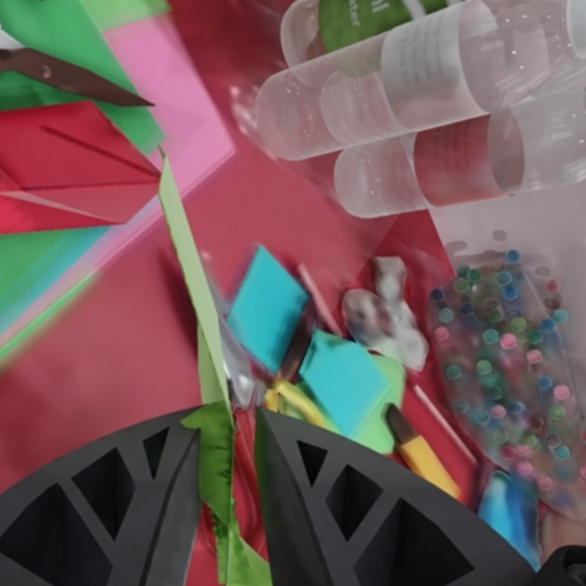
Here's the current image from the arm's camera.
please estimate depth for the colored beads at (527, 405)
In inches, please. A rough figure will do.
26 inches
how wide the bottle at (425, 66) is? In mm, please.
62 millimetres
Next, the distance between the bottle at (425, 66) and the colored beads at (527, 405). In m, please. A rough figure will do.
0.41 metres
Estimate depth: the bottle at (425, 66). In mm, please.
366 millimetres
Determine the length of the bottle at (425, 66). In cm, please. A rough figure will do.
19 centimetres
